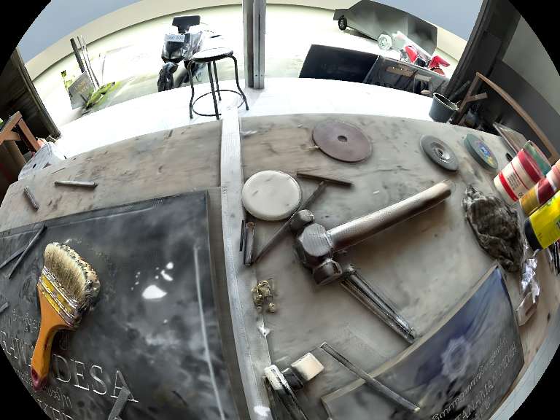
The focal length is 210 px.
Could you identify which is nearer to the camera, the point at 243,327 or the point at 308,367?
the point at 308,367

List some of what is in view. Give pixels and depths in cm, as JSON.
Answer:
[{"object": "orange handled paint brush", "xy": [63, 278], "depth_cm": 14.3}, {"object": "steel ruler", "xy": [243, 295], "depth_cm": 19.6}, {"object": "chisel", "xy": [394, 316], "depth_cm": 18.6}, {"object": "white red cylindrical container", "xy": [512, 190], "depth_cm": 27.6}, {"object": "dark crumpled cloth", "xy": [499, 218], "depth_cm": 23.9}, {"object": "hammer", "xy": [310, 249], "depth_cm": 20.2}]

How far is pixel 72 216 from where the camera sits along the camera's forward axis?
0.670 ft

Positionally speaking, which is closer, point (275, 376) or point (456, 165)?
point (275, 376)

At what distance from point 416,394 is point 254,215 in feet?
0.893

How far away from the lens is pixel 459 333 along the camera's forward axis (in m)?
0.159

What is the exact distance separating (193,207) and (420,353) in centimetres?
29.5

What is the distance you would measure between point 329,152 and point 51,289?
423 mm

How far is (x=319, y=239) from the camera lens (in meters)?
0.208

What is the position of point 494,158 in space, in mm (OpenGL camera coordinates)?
(582, 140, -360)

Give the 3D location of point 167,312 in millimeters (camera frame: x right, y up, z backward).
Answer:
(-105, -96, -165)

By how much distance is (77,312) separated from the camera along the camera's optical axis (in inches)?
5.27

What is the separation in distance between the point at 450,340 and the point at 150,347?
31.6 centimetres

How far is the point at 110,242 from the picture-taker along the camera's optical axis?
0.194 m

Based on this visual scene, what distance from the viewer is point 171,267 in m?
0.189

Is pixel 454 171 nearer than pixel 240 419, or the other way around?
pixel 240 419

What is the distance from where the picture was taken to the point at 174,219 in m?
0.217

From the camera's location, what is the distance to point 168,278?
0.183 meters
